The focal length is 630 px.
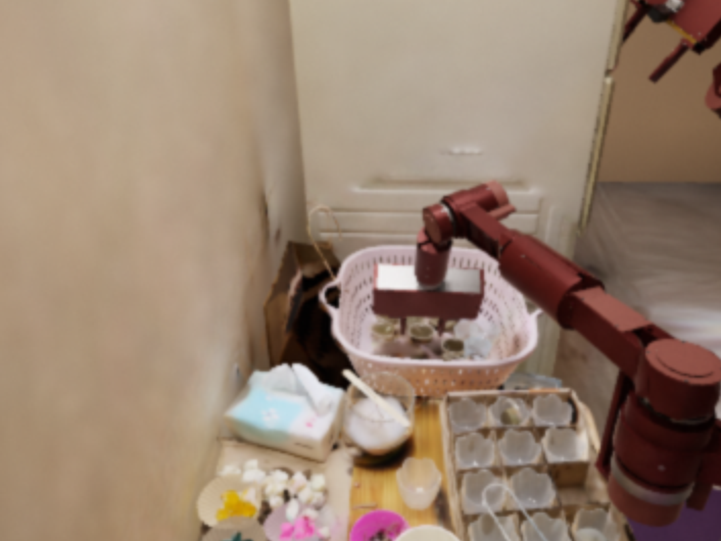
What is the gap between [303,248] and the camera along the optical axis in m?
1.136

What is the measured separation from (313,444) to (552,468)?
0.307 m

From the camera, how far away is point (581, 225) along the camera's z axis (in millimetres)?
1098

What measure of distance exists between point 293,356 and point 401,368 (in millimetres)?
268

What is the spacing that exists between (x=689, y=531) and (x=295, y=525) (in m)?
0.961

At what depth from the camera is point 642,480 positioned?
52.5 centimetres

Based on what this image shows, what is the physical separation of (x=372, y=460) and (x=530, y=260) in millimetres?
375

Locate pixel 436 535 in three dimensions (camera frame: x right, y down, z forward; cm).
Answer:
(8.2, 28.5, 68.1)

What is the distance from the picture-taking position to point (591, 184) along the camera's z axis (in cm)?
105.0

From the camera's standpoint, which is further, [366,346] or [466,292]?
[366,346]

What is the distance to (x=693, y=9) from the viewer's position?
37.81 inches

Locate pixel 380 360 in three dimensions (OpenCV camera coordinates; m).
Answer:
(0.029, 0.123, 0.867)

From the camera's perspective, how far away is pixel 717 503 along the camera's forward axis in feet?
4.404

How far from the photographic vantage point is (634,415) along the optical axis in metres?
0.516

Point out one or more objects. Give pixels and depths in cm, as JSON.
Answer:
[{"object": "tissue pack", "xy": [254, 419], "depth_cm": 86.0}, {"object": "translucent flower cup", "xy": [589, 519], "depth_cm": 73.1}, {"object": "pink cup", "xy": [360, 539], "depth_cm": 75.2}]

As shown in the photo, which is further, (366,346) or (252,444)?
(366,346)

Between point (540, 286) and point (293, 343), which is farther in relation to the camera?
point (293, 343)

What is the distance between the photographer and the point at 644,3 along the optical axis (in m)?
1.039
